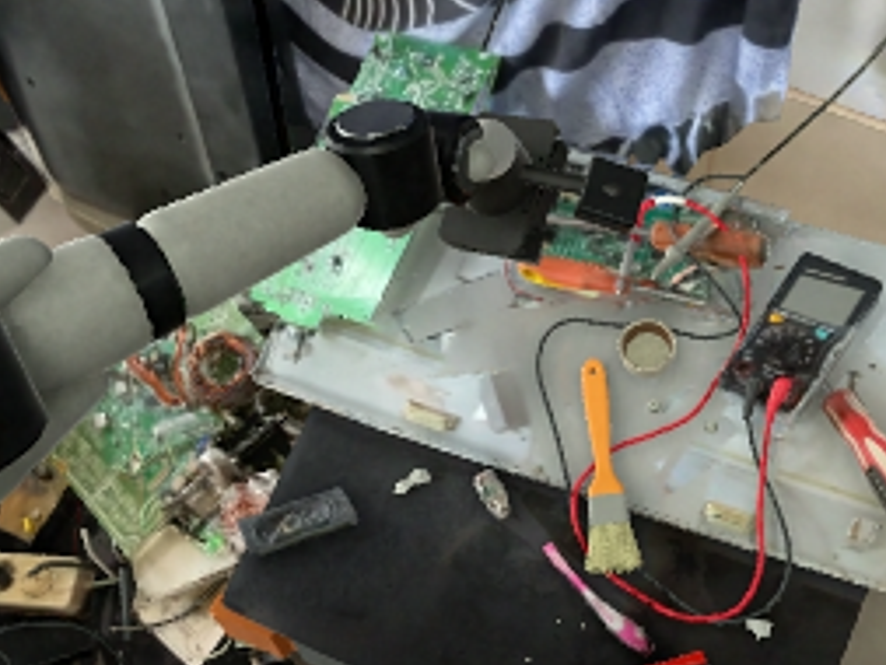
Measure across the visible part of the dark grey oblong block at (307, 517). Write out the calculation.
True size ≈ 8.7 cm
Opposite edges: (245, 538), (350, 504)
Apparent size = √((350 - 245)² + (538 - 504)²) = 110 px
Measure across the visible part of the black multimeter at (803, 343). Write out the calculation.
True size ≈ 7.1 cm
Opposite edges: (760, 314), (836, 366)
Apparent size = √((836 - 760)² + (366 - 314)²) = 92 px
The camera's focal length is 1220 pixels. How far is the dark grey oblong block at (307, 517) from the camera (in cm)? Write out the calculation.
Distance from the camera = focal length · true size / apparent size = 1220 · 8.7 / 110 = 96.5 cm
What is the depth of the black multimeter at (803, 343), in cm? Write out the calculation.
Distance from the camera = focal length · true size / apparent size = 1220 · 7.1 / 92 = 94.2 cm
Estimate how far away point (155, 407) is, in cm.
133.0
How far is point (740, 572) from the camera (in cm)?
95.2
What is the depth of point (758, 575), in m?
0.927
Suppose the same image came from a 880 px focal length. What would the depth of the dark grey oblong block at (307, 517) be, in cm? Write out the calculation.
Distance from the camera = focal length · true size / apparent size = 880 · 8.7 / 110 = 69.6 cm
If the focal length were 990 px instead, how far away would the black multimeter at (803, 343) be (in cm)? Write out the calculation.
Distance from the camera = focal length · true size / apparent size = 990 · 7.1 / 92 = 76.4 cm
